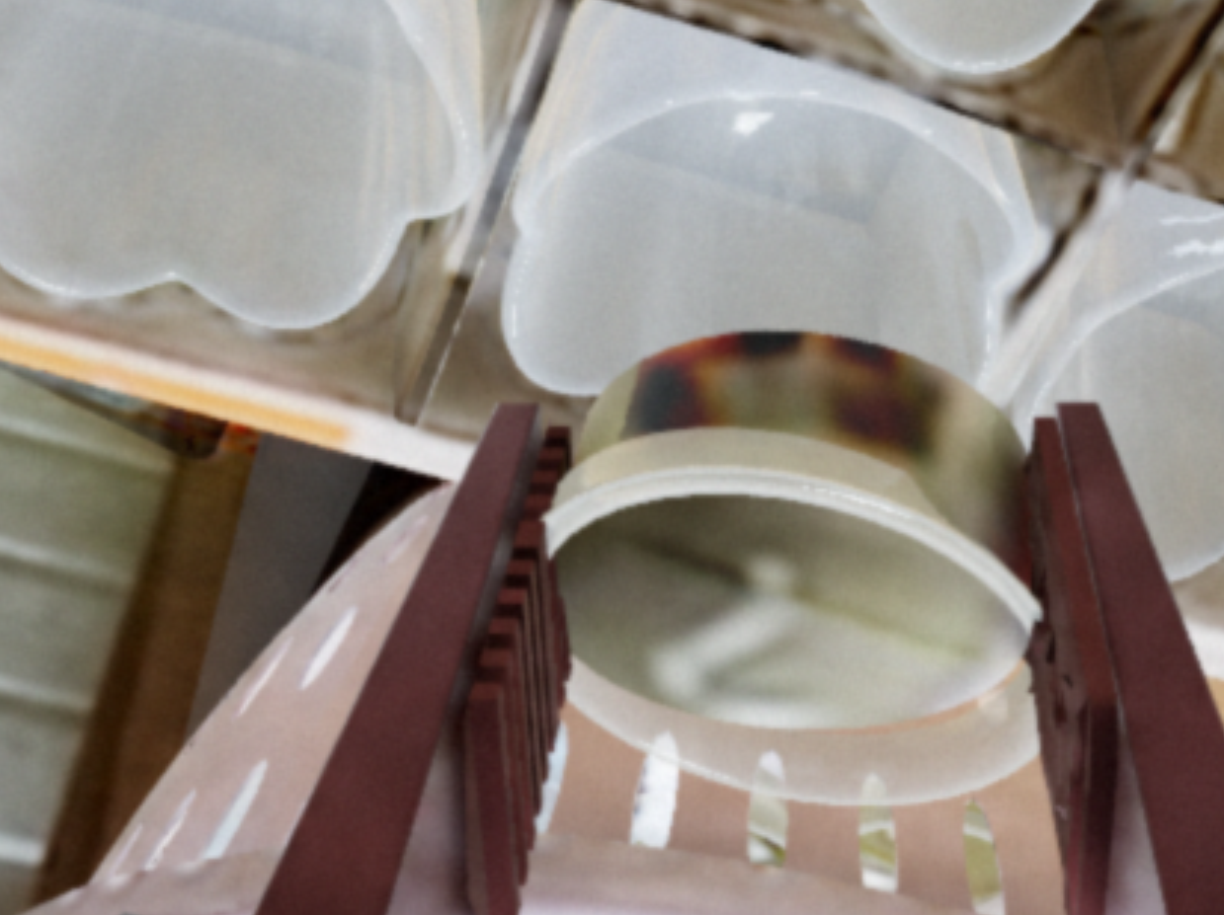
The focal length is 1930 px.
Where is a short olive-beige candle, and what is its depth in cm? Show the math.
Location: (837, 463)
Edge pixels: (557, 567), (1031, 567)
Apparent span = 1031 - 557 = 474 px
Actual span ≈ 4.0 cm
Depth = focal length * actual span / apparent span = 1930 * 4.0 / 474 = 16.3 cm
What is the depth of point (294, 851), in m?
0.118
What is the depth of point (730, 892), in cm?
19.4
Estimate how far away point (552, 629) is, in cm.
16.0
